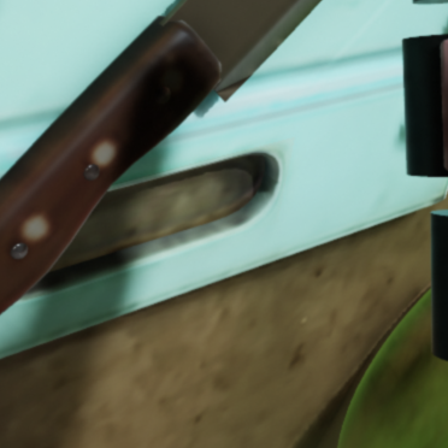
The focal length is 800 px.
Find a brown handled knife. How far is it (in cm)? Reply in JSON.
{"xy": [172, 59], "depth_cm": 20.6}
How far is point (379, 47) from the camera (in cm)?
27.5
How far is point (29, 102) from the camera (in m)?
0.206
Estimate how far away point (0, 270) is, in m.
0.205
